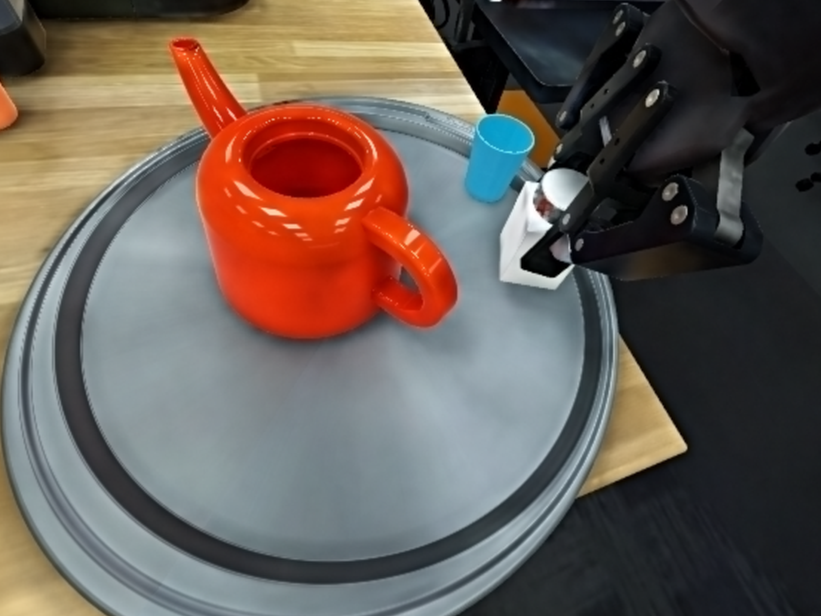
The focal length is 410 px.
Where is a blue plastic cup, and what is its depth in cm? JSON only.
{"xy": [490, 164], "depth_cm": 28.1}
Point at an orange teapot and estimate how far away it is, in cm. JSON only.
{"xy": [296, 224], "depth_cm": 16.9}
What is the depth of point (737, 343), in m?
1.238
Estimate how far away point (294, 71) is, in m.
0.368
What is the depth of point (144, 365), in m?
0.205
